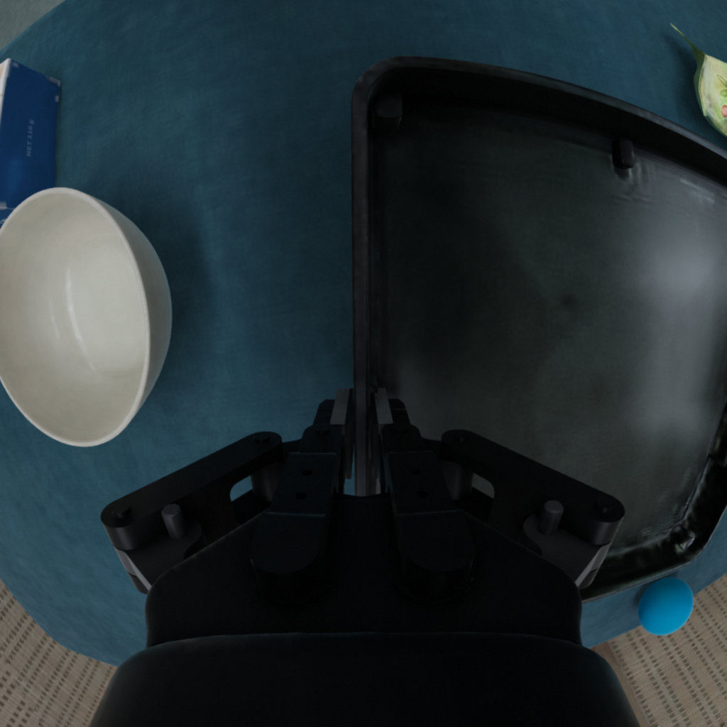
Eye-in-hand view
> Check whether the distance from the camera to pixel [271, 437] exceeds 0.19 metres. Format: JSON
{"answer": false}
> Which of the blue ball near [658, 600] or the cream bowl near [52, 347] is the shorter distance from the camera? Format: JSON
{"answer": "cream bowl"}
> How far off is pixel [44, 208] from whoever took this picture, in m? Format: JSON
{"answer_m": 0.113}
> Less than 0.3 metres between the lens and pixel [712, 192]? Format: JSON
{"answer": true}
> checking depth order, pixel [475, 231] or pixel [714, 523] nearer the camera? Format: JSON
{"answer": "pixel [475, 231]"}
